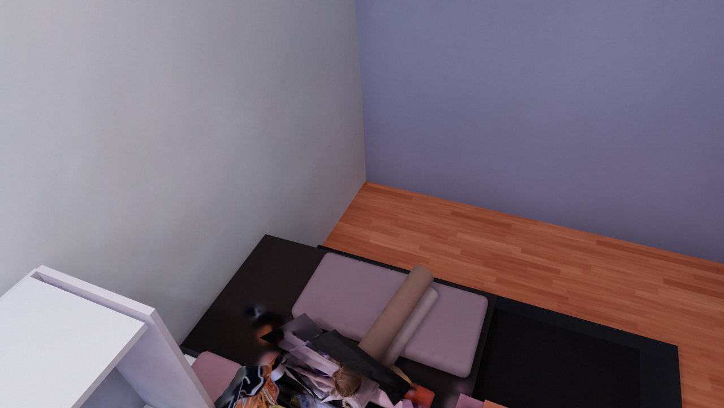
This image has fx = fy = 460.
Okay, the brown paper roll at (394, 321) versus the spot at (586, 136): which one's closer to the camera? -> The brown paper roll at (394, 321)
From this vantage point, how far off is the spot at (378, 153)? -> 2.61 metres
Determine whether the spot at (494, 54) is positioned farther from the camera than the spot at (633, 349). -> Yes
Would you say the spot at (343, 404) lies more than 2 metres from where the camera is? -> No
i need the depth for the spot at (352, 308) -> 1.46 metres
